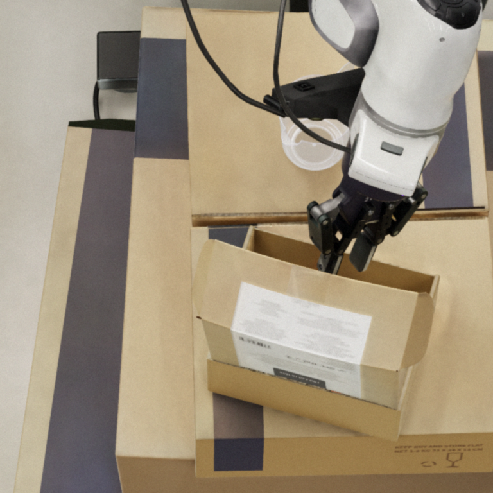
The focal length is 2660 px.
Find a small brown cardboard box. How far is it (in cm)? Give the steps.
Position in the image: (299, 311)
Edge pixels: (192, 298), (421, 359)
Span in the image = √((421 - 192)² + (359 - 298)²) = 237 px
Actual span ≈ 22.3 cm
Distance = focal length · actual span / span in the image = 2660 · 22.3 / 237 = 250.3 cm
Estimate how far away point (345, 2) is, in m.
2.427
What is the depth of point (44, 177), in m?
3.606
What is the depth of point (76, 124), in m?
3.269
